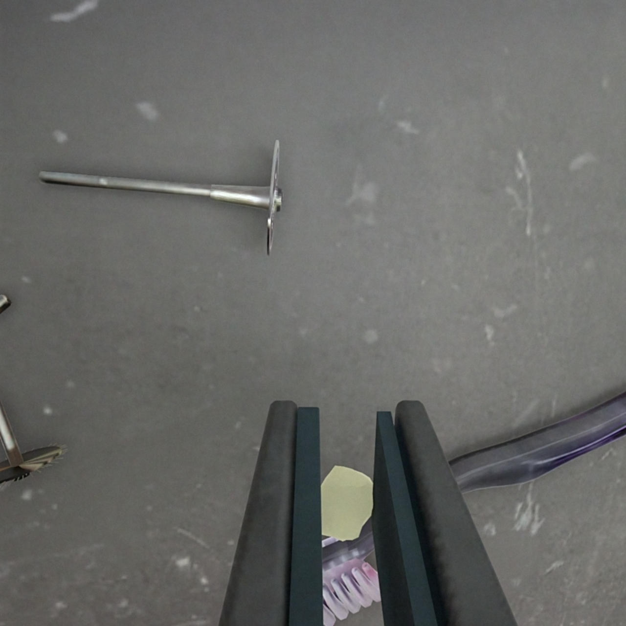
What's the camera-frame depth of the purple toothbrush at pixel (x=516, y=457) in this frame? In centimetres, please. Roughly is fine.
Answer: Approx. 14 centimetres.
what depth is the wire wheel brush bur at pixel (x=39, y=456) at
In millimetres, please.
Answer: Approx. 117 millimetres.
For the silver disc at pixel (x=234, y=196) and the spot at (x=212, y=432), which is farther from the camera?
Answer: The spot at (x=212, y=432).
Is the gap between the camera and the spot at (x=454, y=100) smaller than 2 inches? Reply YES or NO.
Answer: NO.
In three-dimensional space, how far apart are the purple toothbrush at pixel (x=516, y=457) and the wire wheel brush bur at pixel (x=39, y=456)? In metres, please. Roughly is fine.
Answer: Approx. 0.11 metres.
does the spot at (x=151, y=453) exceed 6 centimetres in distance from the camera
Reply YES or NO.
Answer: YES.
